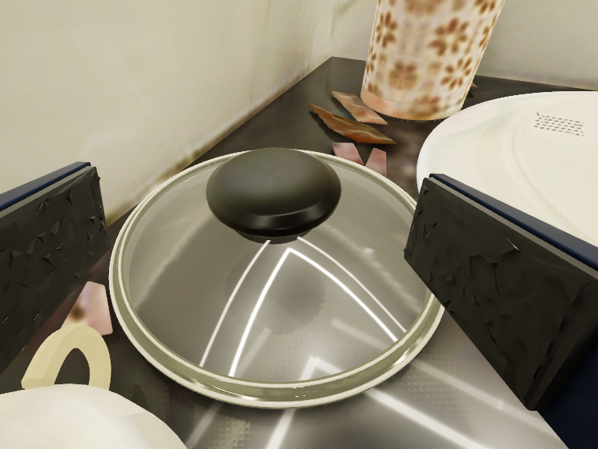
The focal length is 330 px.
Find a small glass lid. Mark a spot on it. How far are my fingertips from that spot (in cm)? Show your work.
Where the fingertips would meet: pixel (258, 213), depth ≈ 9.4 cm
Small glass lid: pixel (251, 292), depth ≈ 12.3 cm
Ahead = object depth − fingertip depth = 12.3 − 9.4 = 2.9 cm
Right of the fingertips ≈ -0.2 cm
Down from the fingertips ≈ 2.9 cm
Total distance = √(ahead² + right² + down²) = √(2.9² + (-0.2)² + 2.9²) = 4.1 cm
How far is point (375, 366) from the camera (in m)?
0.11
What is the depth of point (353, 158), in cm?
21.0
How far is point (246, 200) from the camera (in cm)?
12.7
